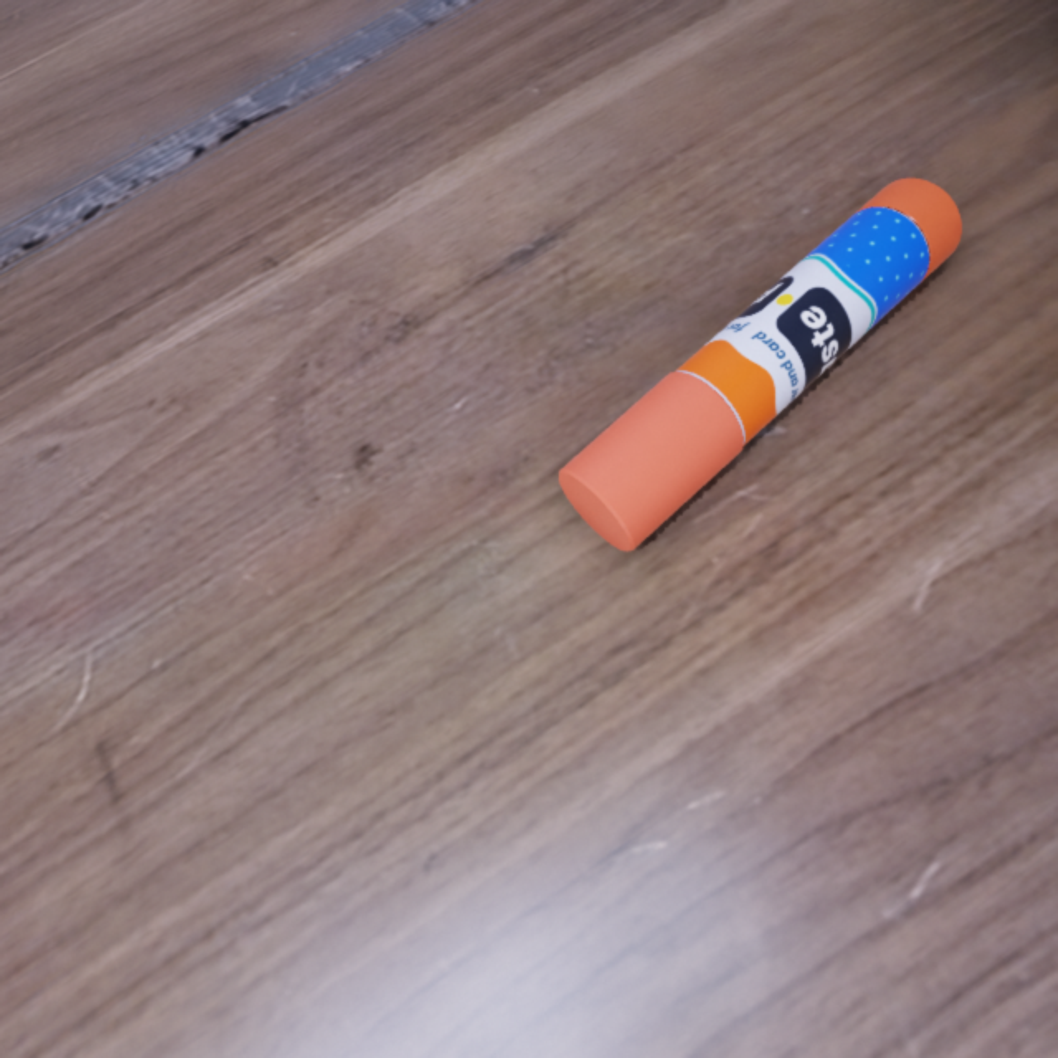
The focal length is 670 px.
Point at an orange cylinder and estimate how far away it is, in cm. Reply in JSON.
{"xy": [703, 432], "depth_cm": 14.6}
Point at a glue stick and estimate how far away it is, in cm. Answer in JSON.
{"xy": [820, 300], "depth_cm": 15.3}
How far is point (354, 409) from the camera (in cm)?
18.8
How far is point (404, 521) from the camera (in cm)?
17.3
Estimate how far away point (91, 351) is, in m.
0.209
